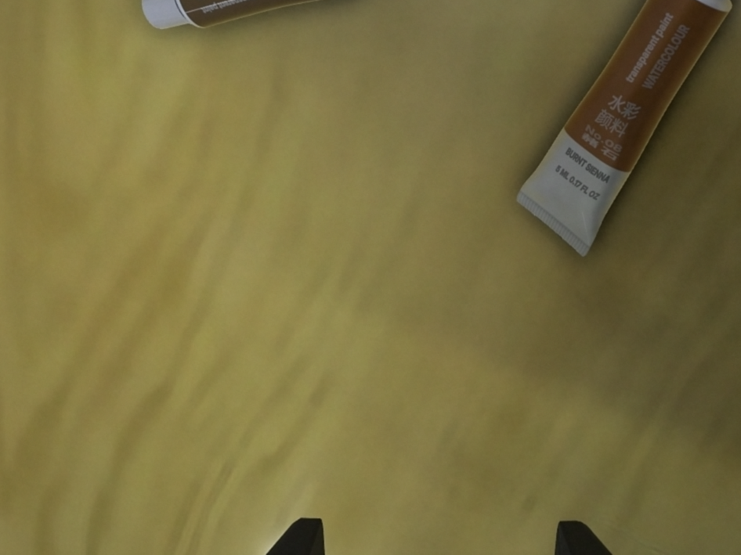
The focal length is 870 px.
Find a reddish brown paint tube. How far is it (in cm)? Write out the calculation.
Pixel: (580, 194)
Edges: (590, 88), (656, 127)
Apparent size = sqrt((656 - 590)**2 + (127 - 88)**2) = 77 px
Physical size ~ 1.4 cm
Distance = focal length * physical size / apparent size = 870 * 1.4 / 77 = 15.8 cm
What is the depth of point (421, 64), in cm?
17.8
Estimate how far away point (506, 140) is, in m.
0.177
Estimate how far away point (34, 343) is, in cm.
25.9
